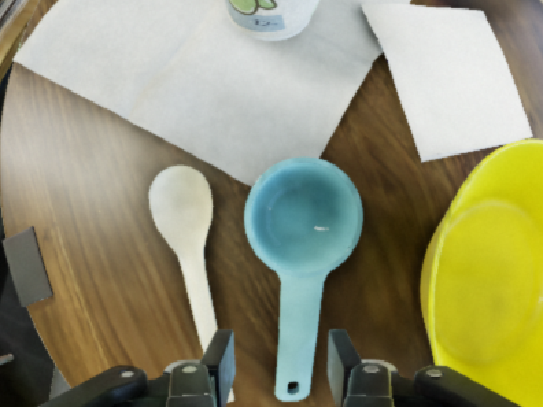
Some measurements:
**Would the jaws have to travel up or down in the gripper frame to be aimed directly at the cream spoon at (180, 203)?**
It's up.

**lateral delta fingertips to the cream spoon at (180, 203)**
That's 59 mm to the left.

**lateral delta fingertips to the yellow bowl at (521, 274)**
That's 184 mm to the right.

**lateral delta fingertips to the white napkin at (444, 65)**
That's 123 mm to the right.

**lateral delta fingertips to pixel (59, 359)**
That's 146 mm to the left.

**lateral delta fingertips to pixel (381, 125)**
That's 67 mm to the right.

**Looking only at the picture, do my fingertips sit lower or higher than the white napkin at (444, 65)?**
In the picture, the fingertips appear lower than the white napkin at (444, 65).

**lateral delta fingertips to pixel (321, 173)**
That's 23 mm to the right.

